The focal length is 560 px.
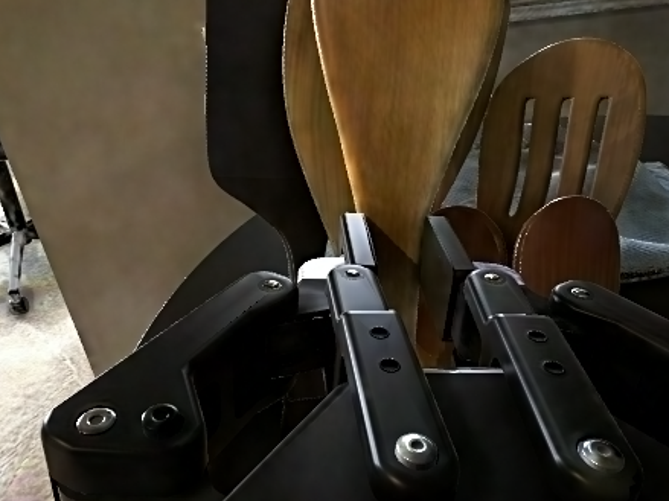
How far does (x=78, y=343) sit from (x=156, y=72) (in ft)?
3.235

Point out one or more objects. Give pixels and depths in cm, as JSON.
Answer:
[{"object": "wooden fork spoon", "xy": [396, 127], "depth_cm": 16.4}, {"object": "slotted wooden utensil", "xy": [558, 70], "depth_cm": 20.8}]

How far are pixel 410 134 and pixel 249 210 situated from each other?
3.085 feet

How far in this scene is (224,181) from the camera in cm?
21.7

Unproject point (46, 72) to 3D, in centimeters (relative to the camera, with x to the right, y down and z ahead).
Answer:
(-44.5, -27.6, 86.2)

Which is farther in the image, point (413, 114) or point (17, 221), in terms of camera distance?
point (17, 221)

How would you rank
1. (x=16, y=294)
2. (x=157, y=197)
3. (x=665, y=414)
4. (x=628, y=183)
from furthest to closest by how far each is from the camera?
(x=16, y=294) > (x=157, y=197) > (x=628, y=183) > (x=665, y=414)

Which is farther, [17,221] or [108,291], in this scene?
[17,221]

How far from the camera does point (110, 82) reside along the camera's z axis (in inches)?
35.28

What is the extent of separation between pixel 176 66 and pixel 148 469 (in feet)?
3.041

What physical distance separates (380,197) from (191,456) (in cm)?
10.4

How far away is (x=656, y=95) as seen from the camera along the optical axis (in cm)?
122.5

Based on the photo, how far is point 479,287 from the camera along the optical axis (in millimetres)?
125

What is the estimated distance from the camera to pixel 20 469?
1250 mm

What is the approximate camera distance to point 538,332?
10.1 centimetres

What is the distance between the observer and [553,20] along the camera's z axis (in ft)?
3.484

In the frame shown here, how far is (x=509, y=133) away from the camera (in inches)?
8.59

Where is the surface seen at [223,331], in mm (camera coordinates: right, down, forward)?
(-21, 15, 104)
